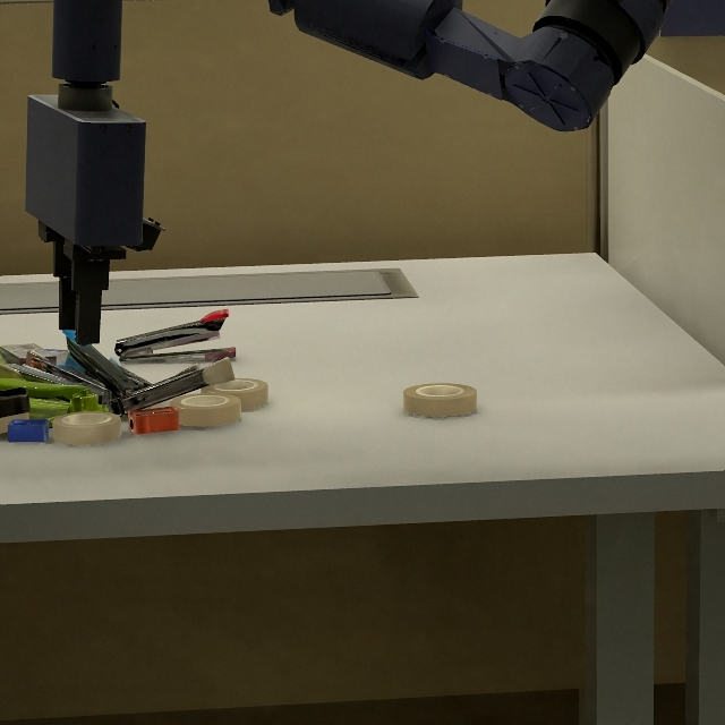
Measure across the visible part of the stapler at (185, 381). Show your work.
Real span ≈ 9.5 cm
Opposite edges: (109, 406), (232, 366)
Span in pixels = √((232 - 109)² + (406 - 366)²) = 129 px
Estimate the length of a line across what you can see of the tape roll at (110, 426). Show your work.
Real span ≈ 4.6 cm
Opposite edges: (53, 428), (121, 428)
Span in pixels = 121 - 53 = 68 px
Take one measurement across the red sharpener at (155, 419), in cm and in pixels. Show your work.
Real span ≈ 3.5 cm
Opposite edges: (128, 423), (178, 417)
Span in pixels = √((178 - 128)² + (423 - 417)²) = 50 px
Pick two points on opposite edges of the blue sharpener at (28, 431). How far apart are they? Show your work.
Real span ≈ 2.8 cm
Opposite edges: (8, 431), (48, 431)
Span in pixels = 48 - 8 = 40 px
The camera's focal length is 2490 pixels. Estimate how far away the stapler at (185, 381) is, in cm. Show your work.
Depth = focal length × real span / span in pixels = 2490 × 9.5 / 129 = 183.4 cm
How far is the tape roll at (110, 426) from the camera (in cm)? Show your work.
Depth = focal length × real span / span in pixels = 2490 × 4.6 / 68 = 168.4 cm
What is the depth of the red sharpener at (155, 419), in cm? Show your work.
Depth = focal length × real span / span in pixels = 2490 × 3.5 / 50 = 174.3 cm
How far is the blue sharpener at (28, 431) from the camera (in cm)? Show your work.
Depth = focal length × real span / span in pixels = 2490 × 2.8 / 40 = 174.3 cm
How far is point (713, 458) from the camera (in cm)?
163.0
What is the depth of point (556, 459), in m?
1.635
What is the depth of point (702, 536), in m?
2.125
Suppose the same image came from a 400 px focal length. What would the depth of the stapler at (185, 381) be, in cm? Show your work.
Depth = focal length × real span / span in pixels = 400 × 9.5 / 129 = 29.5 cm
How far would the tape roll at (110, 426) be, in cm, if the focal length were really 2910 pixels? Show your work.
Depth = focal length × real span / span in pixels = 2910 × 4.6 / 68 = 196.9 cm
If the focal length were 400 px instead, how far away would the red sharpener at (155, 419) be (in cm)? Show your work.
Depth = focal length × real span / span in pixels = 400 × 3.5 / 50 = 28.0 cm
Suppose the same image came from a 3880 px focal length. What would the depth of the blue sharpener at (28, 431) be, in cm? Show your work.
Depth = focal length × real span / span in pixels = 3880 × 2.8 / 40 = 271.6 cm
